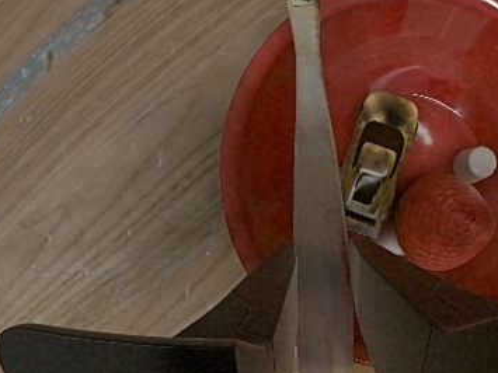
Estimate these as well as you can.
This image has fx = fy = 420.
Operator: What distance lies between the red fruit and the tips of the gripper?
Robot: 69mm.
